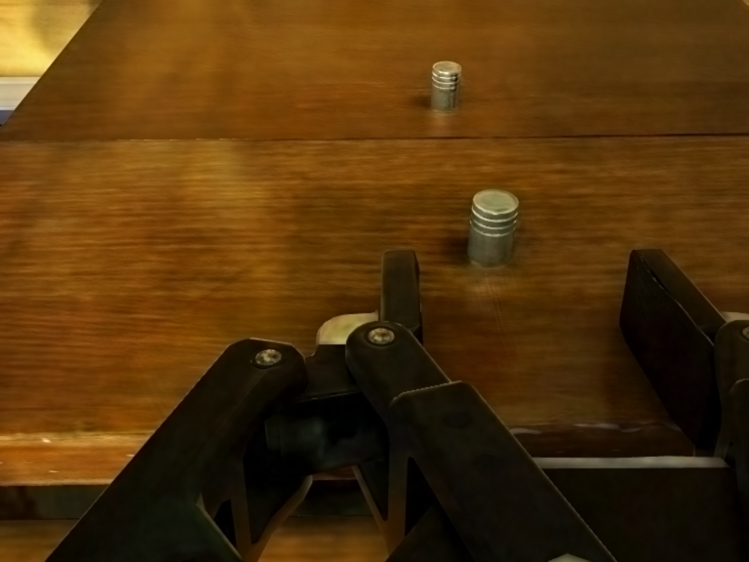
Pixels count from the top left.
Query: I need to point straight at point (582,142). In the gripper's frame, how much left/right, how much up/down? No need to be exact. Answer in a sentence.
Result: To line the gripper up with point (582,142) in its own frame, it should move 3 centimetres to the right and 1 centimetre up.
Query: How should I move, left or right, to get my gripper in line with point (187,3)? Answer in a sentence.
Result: For alignment with point (187,3), the direction of travel is left.
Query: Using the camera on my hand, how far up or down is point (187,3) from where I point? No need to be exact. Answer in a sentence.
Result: Aligning the fingers with point (187,3), as seen in the wrist camera, takes a vertical move of 4 centimetres up.
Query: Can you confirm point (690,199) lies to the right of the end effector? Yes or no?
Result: yes
